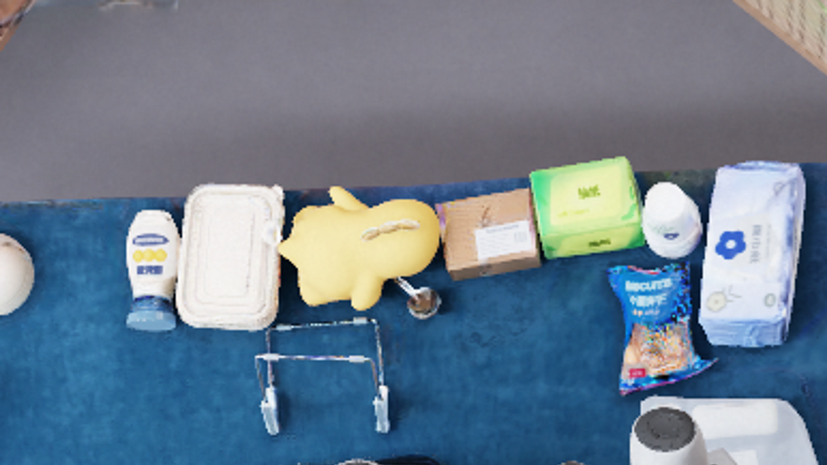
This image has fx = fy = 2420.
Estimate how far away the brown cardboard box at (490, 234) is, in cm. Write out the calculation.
Actual span ≈ 10.4 cm
Edge pixels: (483, 195), (497, 273)
Apparent span = √((497 - 483)² + (273 - 195)²) = 79 px
Distance = focal length × actual span / apparent span = 2420 × 10.4 / 79 = 318.6 cm
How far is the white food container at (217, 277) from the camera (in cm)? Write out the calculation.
Actual span ≈ 18.7 cm
Edge pixels: (224, 325), (234, 184)
Apparent span = √((234 - 224)² + (325 - 184)²) = 141 px
Distance = focal length × actual span / apparent span = 2420 × 18.7 / 141 = 321.0 cm
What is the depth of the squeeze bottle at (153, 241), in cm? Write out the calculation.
Actual span ≈ 11.4 cm
Edge pixels: (153, 210), (153, 295)
Apparent span = 295 - 210 = 85 px
Distance = focal length × actual span / apparent span = 2420 × 11.4 / 85 = 324.6 cm
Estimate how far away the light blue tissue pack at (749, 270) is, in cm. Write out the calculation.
Actual span ≈ 24.1 cm
Edge pixels: (741, 346), (762, 160)
Apparent span = √((762 - 741)² + (346 - 160)²) = 187 px
Distance = focal length × actual span / apparent span = 2420 × 24.1 / 187 = 311.9 cm
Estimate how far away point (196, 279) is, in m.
3.143
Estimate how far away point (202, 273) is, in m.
3.145
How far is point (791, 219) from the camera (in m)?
3.100
